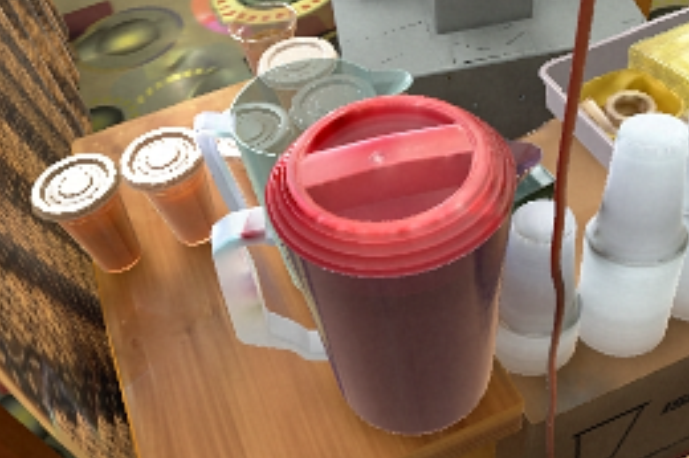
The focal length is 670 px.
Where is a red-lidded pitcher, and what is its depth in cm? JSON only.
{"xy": [438, 329], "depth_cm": 46.6}
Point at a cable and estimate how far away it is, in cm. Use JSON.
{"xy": [560, 183], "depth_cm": 38.9}
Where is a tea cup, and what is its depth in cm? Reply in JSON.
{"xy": [192, 205], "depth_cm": 73.5}
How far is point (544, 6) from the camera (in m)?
1.15
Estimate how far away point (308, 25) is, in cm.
168.3
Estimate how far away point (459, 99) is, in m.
1.12
